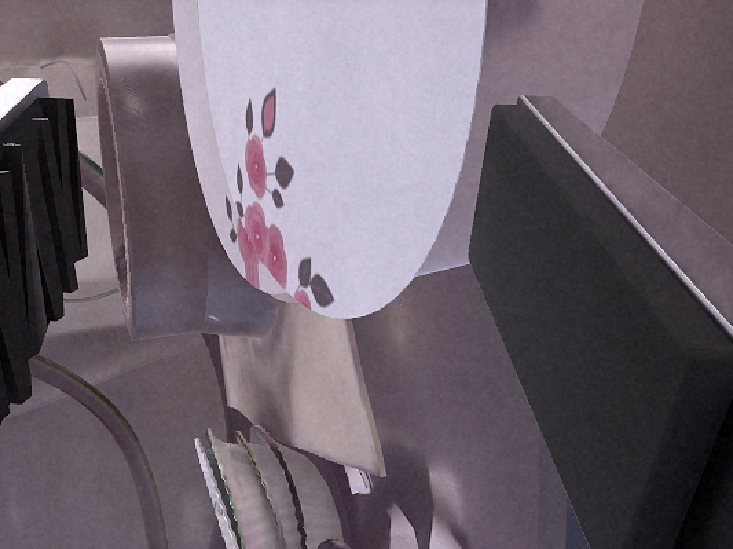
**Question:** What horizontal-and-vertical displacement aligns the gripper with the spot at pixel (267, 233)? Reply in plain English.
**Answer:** 0.008 m to the left and 0.084 m down to line up with the spot at pixel (267, 233).

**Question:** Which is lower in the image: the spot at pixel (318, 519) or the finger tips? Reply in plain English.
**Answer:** In the image, the spot at pixel (318, 519) appears lower than the finger tips.

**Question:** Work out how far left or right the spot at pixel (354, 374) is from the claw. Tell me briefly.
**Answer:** 0.030 m to the right or so.

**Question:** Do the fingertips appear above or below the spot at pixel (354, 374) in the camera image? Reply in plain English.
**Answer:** In the camera image, the fingertips are above the spot at pixel (354, 374).

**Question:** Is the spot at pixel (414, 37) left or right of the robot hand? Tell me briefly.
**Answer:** That's right.

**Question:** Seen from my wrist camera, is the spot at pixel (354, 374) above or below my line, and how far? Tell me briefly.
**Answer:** Roughly 0.186 m down.

